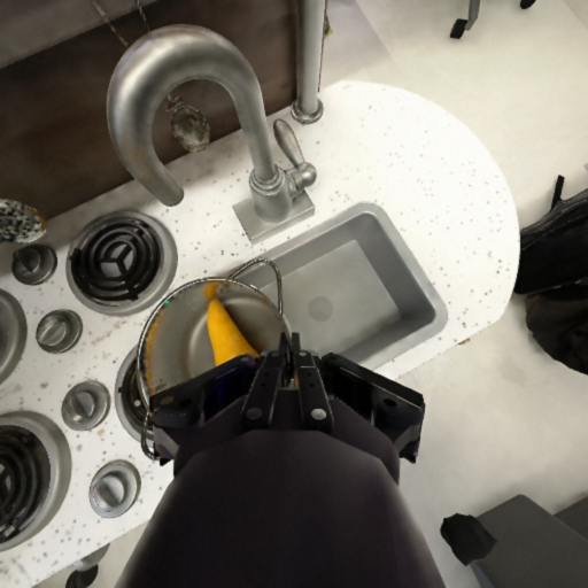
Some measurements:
dist pixel 496,198 to the hanging utensil at 198,136, in cm? A rough figure will do. Just the number. 37
dist the tap lever at 292,151 to the tap spout at 169,63, in cm? A rough figure will do. Just the number. 16
dist the hob knob at 109,496 to the desk chair at 473,13, in cm? A rough figure will do. Just the number. 178
dist pixel 368,21 to pixel 237,142, in cm? A rough figure will do. Just the number. 134
dist pixel 163,351 to pixel 12,555, in cm? A rough figure will do. Just the number. 29
dist pixel 21,518 to pixel 22,425, in cm? A rough figure will do. Just the number. 9
which is deeper the hanging utensil at 198,136 or the tap spout at 169,63 hanging utensil
